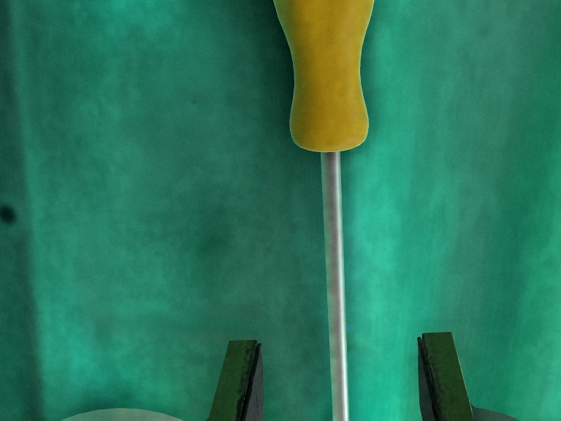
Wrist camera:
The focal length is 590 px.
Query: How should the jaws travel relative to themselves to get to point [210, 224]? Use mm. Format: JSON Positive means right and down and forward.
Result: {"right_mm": -43, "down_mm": -18, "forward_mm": 54}
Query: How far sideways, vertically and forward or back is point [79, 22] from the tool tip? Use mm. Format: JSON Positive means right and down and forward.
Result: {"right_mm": -77, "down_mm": -82, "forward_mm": 57}
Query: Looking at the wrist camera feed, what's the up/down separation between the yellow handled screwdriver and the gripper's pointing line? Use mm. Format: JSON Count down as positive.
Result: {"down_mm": -59}
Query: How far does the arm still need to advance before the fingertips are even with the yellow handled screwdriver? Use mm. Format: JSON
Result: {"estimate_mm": 32}
